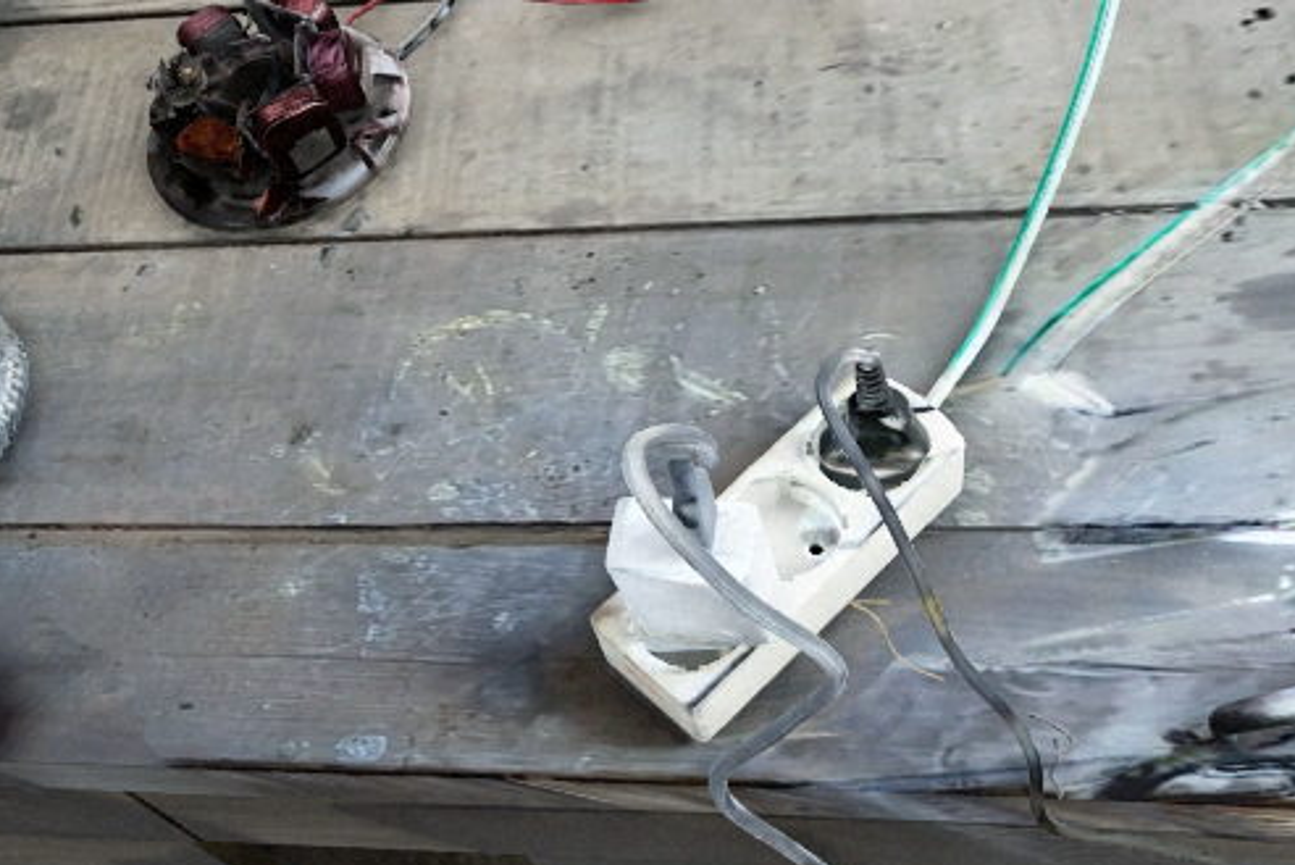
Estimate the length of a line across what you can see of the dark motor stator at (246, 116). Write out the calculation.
Physical size ≈ 10.9 cm
Edge pixels: (149, 116), (409, 116)
Apparent size = 409 - 149 = 260 px
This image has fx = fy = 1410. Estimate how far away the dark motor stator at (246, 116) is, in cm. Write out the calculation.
Depth = focal length · physical size / apparent size = 1410 · 10.9 / 260 = 59.1 cm
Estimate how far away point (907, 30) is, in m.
0.600
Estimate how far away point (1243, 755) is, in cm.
43.3
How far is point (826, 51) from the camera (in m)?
0.601
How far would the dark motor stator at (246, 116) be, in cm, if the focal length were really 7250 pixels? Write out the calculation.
Depth = focal length · physical size / apparent size = 7250 · 10.9 / 260 = 303.9 cm
